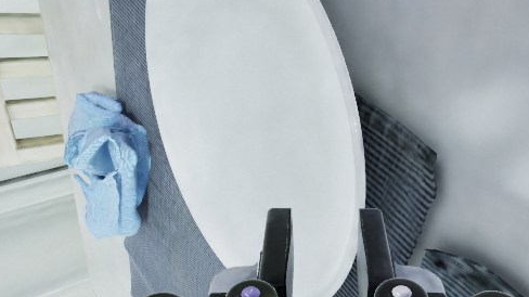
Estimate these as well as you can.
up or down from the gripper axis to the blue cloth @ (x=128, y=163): down
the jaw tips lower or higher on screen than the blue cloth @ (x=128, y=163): lower
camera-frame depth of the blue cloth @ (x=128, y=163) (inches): 16.2
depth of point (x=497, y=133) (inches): 7.1
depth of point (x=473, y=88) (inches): 7.1
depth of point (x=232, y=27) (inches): 10.7
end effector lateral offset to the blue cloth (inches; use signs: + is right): -5.8
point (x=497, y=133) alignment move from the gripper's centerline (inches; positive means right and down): [+2.2, -0.8]
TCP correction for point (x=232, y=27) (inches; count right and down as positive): [-1.8, -1.2]
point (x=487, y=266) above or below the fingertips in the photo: below
